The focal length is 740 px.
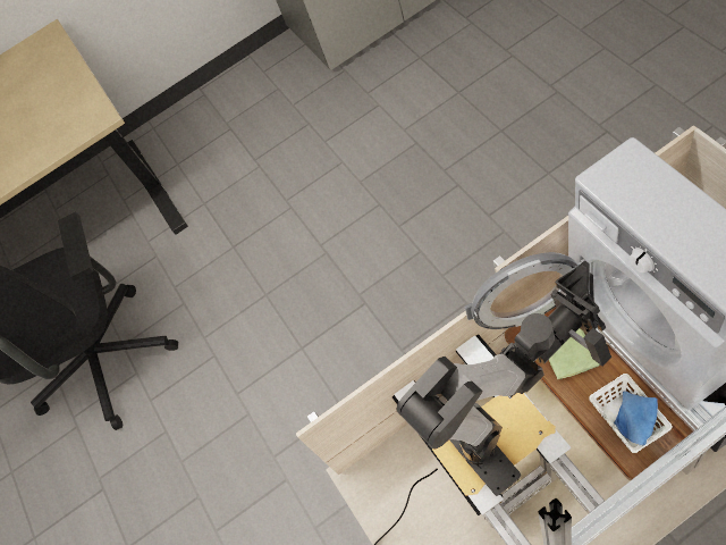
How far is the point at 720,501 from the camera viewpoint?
2.270 m

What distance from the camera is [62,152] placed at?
2.665m

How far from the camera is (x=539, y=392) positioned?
1.819m

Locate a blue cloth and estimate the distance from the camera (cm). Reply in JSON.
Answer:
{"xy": [640, 424], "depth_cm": 154.2}

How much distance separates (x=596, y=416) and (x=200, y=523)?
5.243 ft

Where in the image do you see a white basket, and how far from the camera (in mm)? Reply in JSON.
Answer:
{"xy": [605, 411], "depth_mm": 1626}

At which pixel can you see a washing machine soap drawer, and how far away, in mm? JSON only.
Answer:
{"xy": [596, 215], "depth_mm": 1376}

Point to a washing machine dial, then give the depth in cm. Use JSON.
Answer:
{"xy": [638, 261], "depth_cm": 130.7}

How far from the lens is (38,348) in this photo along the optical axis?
247.8 centimetres

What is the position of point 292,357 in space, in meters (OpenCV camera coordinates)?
(-0.276, 0.329, 2.870)

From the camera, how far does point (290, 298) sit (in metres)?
3.002

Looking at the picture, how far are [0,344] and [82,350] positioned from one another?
0.320 metres

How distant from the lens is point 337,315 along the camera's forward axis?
291.2 centimetres

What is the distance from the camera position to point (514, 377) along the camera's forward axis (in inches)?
52.39

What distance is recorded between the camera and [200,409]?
2.856 metres

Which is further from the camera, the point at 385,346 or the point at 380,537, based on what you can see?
the point at 385,346

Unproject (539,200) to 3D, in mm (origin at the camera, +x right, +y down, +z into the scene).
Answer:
(705, -288, 2943)

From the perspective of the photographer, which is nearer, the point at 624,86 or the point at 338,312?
the point at 338,312

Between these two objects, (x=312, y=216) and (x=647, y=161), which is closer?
(x=647, y=161)

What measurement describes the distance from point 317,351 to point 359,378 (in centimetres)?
21.1

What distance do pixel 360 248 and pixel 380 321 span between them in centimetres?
35.6
